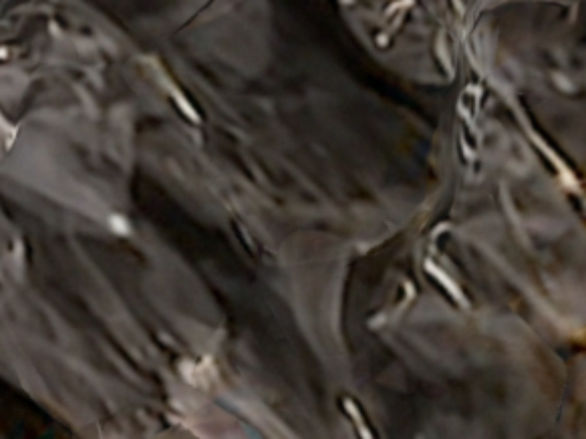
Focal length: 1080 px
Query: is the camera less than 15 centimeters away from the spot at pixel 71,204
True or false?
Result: False
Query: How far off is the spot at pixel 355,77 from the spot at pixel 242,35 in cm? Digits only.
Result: 2.9
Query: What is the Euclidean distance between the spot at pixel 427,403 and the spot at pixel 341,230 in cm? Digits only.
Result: 4.5
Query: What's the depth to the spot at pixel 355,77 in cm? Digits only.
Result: 26.0
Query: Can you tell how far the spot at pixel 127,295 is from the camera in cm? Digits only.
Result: 25.1
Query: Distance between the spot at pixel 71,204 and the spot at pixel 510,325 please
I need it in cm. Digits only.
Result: 10.4
